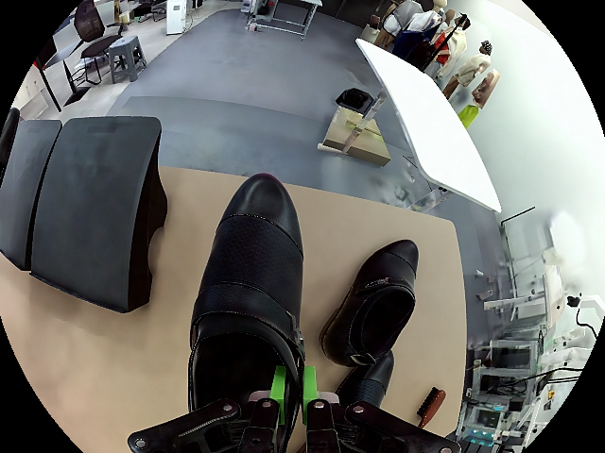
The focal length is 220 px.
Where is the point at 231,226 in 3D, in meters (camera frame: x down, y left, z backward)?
(0.000, 0.059, -0.172)

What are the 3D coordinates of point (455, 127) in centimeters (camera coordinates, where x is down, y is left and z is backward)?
(-50.7, -78.4, -84.2)

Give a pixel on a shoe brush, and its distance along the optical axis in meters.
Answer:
(436, 399), 0.282 meters

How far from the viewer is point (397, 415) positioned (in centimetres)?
27.9

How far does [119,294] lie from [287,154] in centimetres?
149.2

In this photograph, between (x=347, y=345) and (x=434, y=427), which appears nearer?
(x=347, y=345)

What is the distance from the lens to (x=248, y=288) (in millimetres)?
124

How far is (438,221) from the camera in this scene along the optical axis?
48.4cm

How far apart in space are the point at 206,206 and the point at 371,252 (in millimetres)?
300

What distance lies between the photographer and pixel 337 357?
0.783ft

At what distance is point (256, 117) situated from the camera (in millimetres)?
1593

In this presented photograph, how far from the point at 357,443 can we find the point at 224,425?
0.215 ft

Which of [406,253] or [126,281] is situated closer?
[126,281]

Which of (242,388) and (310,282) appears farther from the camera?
(310,282)

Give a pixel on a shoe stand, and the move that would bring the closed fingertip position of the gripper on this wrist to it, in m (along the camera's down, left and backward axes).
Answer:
(77, 210), offset (-0.124, 0.289, -0.052)

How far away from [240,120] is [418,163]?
4.691 feet

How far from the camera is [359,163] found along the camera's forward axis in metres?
1.733

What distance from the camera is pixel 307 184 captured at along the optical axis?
1.493m

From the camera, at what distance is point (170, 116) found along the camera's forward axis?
136.4cm
